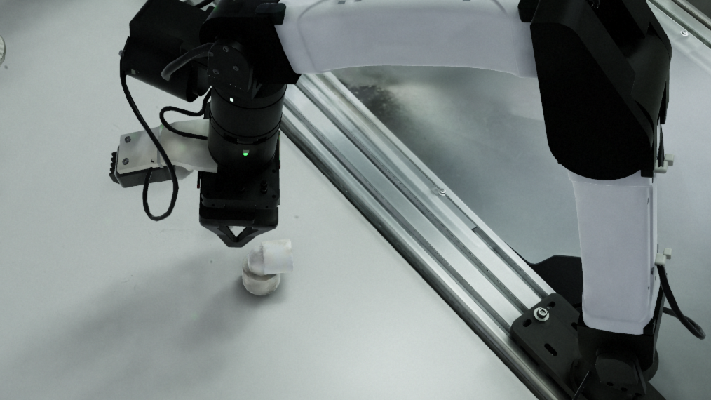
The physical width of the white pipe elbow located at (264, 258) comes out to 5 cm.
The distance from the camera to the white pipe elbow located at (264, 258) is 82 cm.
